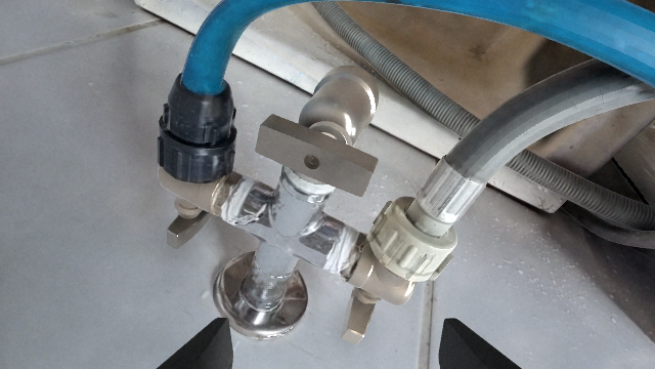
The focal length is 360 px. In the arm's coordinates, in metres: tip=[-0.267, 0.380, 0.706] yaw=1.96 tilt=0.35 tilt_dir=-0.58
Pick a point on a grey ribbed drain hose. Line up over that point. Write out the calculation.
Grey ribbed drain hose: pixel (423, 92)
Going straight down, the gripper lands at: (436, 3)
Error right in the picture ≈ 0.005 m (measured parallel to the ground, though from here the point appears left of the landing spot)
Error up in the picture ≈ -0.052 m
Picture right, in the arm's axes = (cos(yaw), sin(yaw)) = (cos(1.96), sin(1.96)) = (-0.379, 0.925)
Picture up, in the arm's axes = (-sin(yaw), cos(yaw)) = (-0.925, -0.379)
Move = error right × picture right + error up × picture up = 0.005 × (-0.379, 0.925) + (-0.052) × (-0.925, -0.379) = (0.046, 0.024) m
Goal = tip + move = (-0.267, 0.380) + (0.046, 0.024) = (-0.221, 0.404) m
Distance to move = √(0.046² + 0.024²) = 0.052 m
Lined up before the move (within 0.02 m)? 0.052 ≥ 0.02, so no
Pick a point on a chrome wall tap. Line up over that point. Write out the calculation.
Chrome wall tap: pixel (264, 305)
Going straight down, the gripper lands at: (436, 3)
Error right in the picture ≈ -0.056 m
Error up in the picture ≈ -0.081 m
Picture right, in the arm's axes = (cos(yaw), sin(yaw)) = (cos(1.96), sin(1.96)) = (-0.379, 0.925)
Picture up, in the arm's axes = (-sin(yaw), cos(yaw)) = (-0.925, -0.379)
Move = error right × picture right + error up × picture up = -0.056 × (-0.379, 0.925) + (-0.081) × (-0.925, -0.379) = (0.096, -0.021) m
Goal = tip + move = (-0.267, 0.380) + (0.096, -0.021) = (-0.171, 0.359) m
Distance to move = √(0.096² + (-0.021)²) = 0.098 m
Lined up before the move (within 0.02 m)? 0.098 ≥ 0.02, so no
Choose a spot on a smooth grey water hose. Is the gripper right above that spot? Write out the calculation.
Smooth grey water hose: pixel (544, 107)
Going straight down, the gripper lands at: (436, 3)
Error right in the picture ≈ 0.049 m
Error up in the picture ≈ 0.040 m (measured parallel to the ground, though from here the point appears below the landing spot)
Picture right, in the arm's axes = (cos(yaw), sin(yaw)) = (cos(1.96), sin(1.96)) = (-0.379, 0.925)
Picture up, in the arm's axes = (-sin(yaw), cos(yaw)) = (-0.925, -0.379)
Move = error right × picture right + error up × picture up = 0.049 × (-0.379, 0.925) + 0.040 × (-0.925, -0.379) = (-0.056, 0.030) m
Goal = tip + move = (-0.267, 0.380) + (-0.056, 0.030) = (-0.323, 0.410) m
Distance to move = √((-0.056)² + 0.030²) = 0.064 m
Lined up (within 0.02 m)? 0.064 ≥ 0.02, so no
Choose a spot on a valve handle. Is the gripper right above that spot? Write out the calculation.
Valve handle: pixel (364, 311)
Going straight down, the gripper lands at: (436, 3)
Error right in the picture ≈ -0.001 m
Error up in the picture ≈ -0.069 m
Picture right, in the arm's axes = (cos(yaw), sin(yaw)) = (cos(1.96), sin(1.96)) = (-0.379, 0.925)
Picture up, in the arm's axes = (-sin(yaw), cos(yaw)) = (-0.925, -0.379)
Move = error right × picture right + error up × picture up = -0.001 × (-0.379, 0.925) + (-0.069) × (-0.925, -0.379) = (0.064, 0.025) m
Goal = tip + move = (-0.267, 0.380) + (0.064, 0.025) = (-0.203, 0.405) m
Distance to move = √(0.064² + 0.025²) = 0.069 m
Lined up (within 0.02 m)? 0.069 ≥ 0.02, so no
